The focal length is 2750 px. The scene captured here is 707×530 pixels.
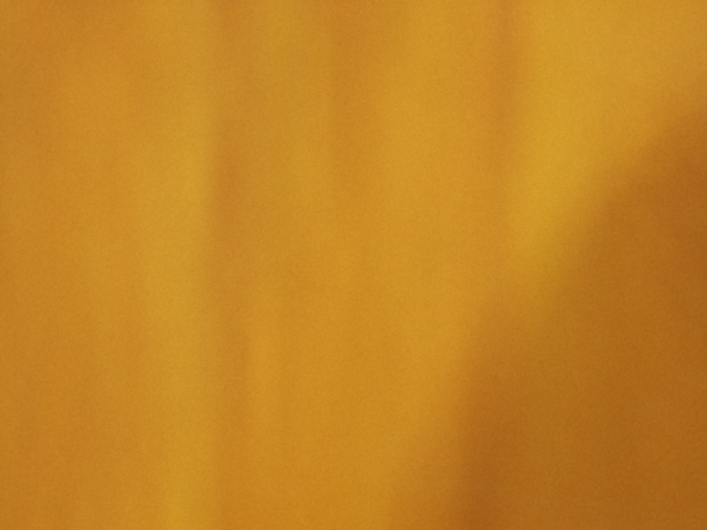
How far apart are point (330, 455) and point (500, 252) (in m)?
0.048

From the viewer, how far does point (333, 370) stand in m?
0.477

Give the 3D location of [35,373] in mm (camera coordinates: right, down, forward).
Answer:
(-55, 19, 476)

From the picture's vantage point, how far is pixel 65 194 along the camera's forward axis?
18.29 inches

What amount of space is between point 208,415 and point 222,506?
18mm

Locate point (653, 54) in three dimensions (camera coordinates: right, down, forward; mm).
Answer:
(50, -35, 459)

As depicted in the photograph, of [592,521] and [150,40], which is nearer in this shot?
[150,40]

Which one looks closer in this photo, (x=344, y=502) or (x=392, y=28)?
(x=392, y=28)

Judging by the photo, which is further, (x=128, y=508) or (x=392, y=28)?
(x=128, y=508)

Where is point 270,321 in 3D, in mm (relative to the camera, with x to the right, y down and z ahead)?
(-14, 10, 474)

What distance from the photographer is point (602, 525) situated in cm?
48.9

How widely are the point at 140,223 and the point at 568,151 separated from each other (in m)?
0.073

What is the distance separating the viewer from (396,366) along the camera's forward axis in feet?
1.566

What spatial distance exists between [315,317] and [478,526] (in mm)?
49

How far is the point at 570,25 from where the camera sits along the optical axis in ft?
1.499

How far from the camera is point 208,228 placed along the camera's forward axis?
0.467 metres

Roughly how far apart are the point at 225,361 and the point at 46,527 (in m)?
0.045

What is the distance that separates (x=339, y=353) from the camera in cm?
47.6

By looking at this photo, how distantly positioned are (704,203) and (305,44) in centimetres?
7.4

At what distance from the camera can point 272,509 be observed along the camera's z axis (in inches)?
19.14

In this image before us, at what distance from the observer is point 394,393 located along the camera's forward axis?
0.479 metres
